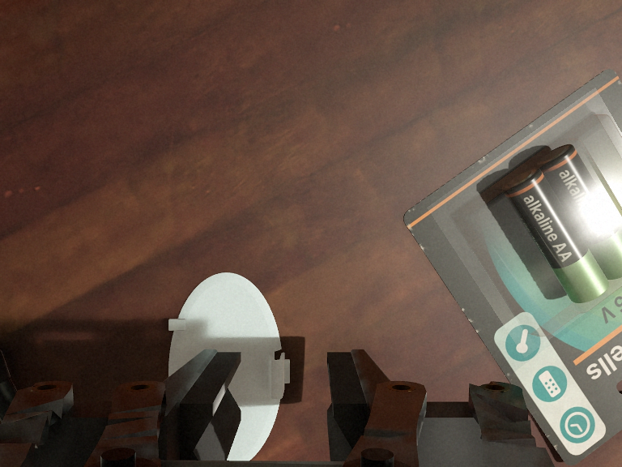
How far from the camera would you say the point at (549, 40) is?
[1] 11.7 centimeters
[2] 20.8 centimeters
[2]
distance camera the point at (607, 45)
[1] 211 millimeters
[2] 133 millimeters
[1]
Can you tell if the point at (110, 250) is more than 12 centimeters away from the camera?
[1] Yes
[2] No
[1]
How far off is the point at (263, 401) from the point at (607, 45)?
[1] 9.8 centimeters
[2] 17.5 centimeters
[2]
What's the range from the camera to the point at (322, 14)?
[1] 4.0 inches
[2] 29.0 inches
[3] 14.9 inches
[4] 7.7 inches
[4]
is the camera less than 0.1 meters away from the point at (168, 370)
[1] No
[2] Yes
[1]
